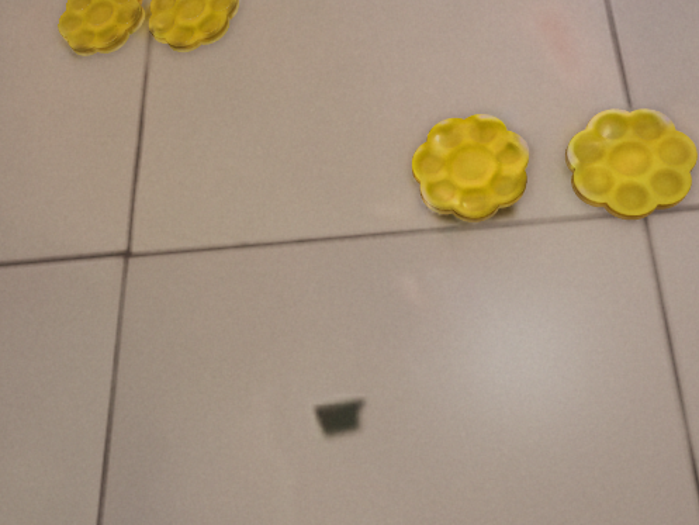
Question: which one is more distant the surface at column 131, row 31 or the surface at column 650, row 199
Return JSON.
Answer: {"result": "surface at column 131, row 31"}

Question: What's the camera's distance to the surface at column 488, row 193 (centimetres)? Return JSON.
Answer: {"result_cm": 45.8}

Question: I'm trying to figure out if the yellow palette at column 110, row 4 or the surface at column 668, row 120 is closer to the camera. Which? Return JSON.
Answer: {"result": "surface at column 668, row 120"}

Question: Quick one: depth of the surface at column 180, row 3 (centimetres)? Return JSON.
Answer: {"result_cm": 58.0}

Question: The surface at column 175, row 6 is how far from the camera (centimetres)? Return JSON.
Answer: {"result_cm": 57.9}

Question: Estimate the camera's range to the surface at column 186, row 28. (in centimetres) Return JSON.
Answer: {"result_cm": 57.2}

